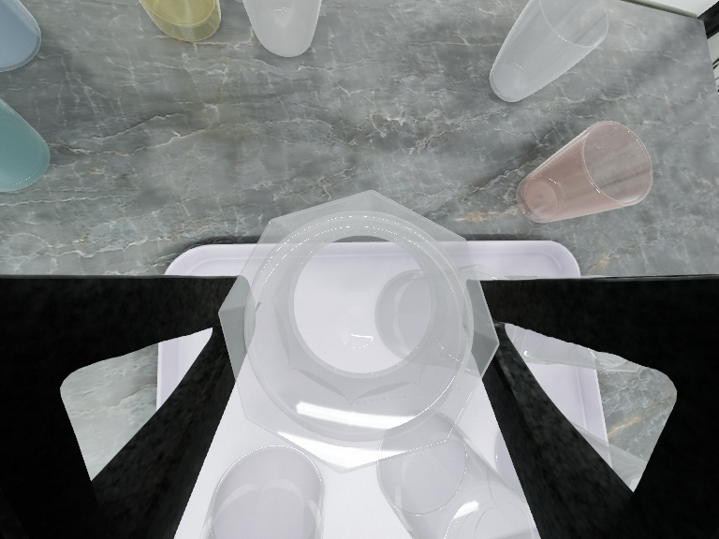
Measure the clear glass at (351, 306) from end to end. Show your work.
Physical size ≈ 6.1 cm
Edges: (321, 204), (395, 458)
Apparent size = √((395 - 321)² + (458 - 204)²) = 265 px
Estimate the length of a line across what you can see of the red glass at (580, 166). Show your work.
Physical size ≈ 6.6 cm
Edges: (574, 138), (591, 214)
Apparent size = √((591 - 574)² + (214 - 138)²) = 78 px
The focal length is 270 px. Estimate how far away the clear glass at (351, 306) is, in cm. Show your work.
Distance from the camera = focal length · physical size / apparent size = 270 · 6.1 / 265 = 6.2 cm
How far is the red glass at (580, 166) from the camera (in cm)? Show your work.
Distance from the camera = focal length · physical size / apparent size = 270 · 6.6 / 78 = 22.8 cm
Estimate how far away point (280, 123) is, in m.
0.248
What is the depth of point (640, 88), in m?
0.357
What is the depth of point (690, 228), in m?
0.339
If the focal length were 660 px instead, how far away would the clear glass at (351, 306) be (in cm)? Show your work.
Distance from the camera = focal length · physical size / apparent size = 660 · 6.1 / 265 = 15.2 cm
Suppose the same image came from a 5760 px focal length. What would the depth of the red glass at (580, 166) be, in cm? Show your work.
Distance from the camera = focal length · physical size / apparent size = 5760 · 6.6 / 78 = 487.4 cm
